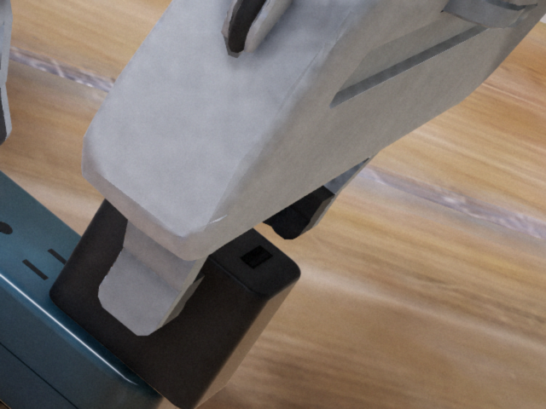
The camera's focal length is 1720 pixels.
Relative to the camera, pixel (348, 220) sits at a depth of 69 cm.
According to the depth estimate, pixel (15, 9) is 68 cm from the camera.
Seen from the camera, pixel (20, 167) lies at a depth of 59 cm.
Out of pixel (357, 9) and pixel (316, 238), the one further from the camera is pixel (316, 238).
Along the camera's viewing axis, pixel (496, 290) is 71 cm out.
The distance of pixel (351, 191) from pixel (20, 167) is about 17 cm.
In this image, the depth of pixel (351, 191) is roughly 71 cm.
